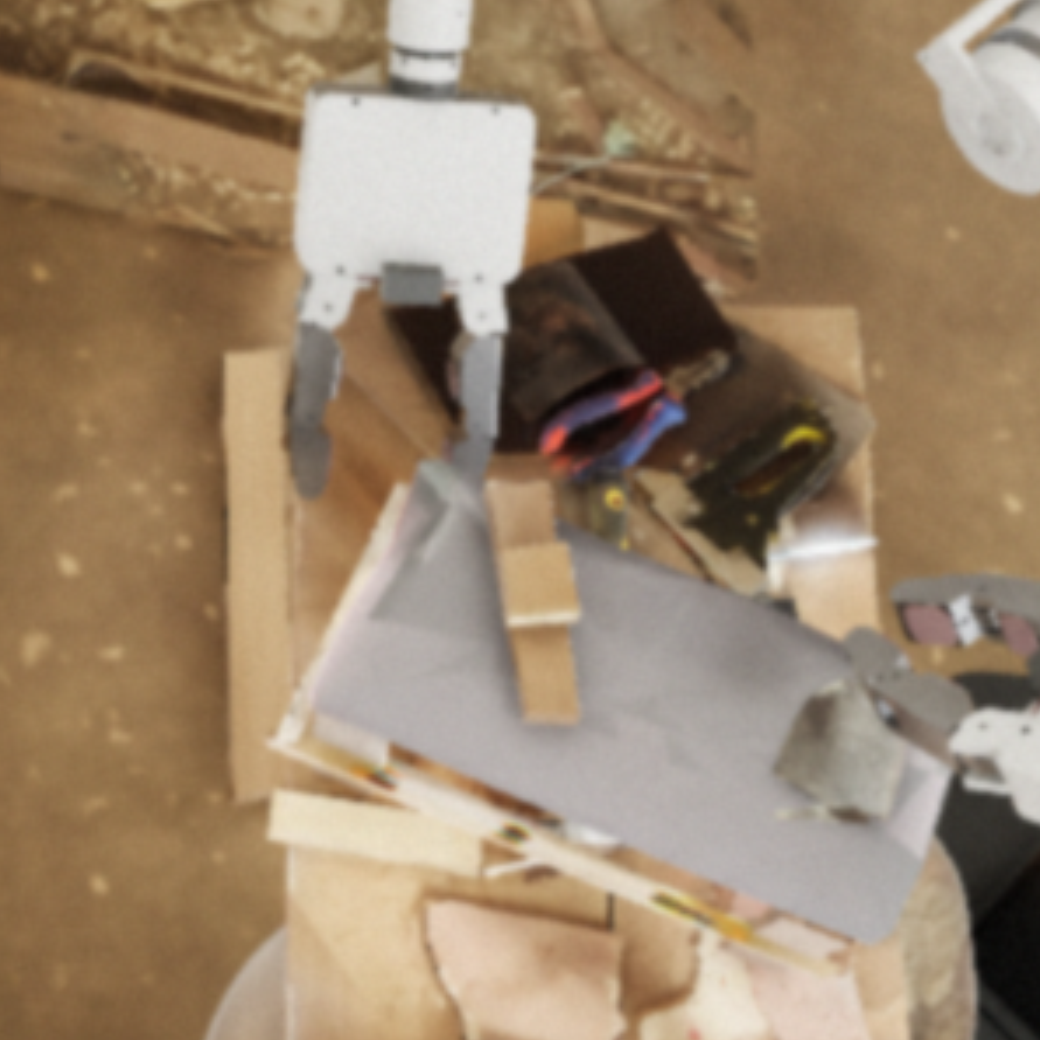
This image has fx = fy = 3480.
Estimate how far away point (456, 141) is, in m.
2.369
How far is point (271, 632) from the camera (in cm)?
343.0
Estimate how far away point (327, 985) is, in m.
2.368
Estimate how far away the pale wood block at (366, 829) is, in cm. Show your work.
Actual size ≈ 14.8 cm
Edges: (269, 812), (478, 850)
Size in the image = √((478 - 269)² + (850 - 812)²) = 212 px
Depth = focal length × actual size / size in the image = 3480 × 14.8 / 212 = 242.9 cm
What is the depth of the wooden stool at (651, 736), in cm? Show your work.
Actual size ≈ 40.5 cm
Edges: (339, 599), (927, 857)
Size in the image = √((927 - 339)² + (857 - 599)²) = 642 px
Depth = focal length × actual size / size in the image = 3480 × 40.5 / 642 = 219.5 cm
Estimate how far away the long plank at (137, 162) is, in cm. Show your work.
Actual size ≈ 11.8 cm
Edges: (126, 212), (149, 109)
Size in the image = √((149 - 126)² + (212 - 109)²) = 106 px
Depth = focal length × actual size / size in the image = 3480 × 11.8 / 106 = 387.4 cm
